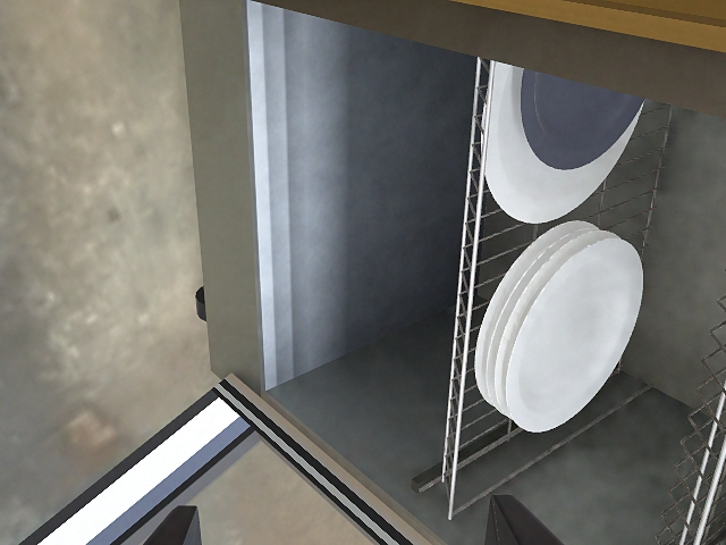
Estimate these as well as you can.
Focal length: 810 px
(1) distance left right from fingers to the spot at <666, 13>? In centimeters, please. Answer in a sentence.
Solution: To be in line with the spot at <666, 13>, the fingertips should slide 18.8 cm to the right.
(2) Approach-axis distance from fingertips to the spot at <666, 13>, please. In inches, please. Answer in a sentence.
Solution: Along the gripper's pointing direction, the spot at <666, 13> lies ahead of the fingertips by 15.0 in.
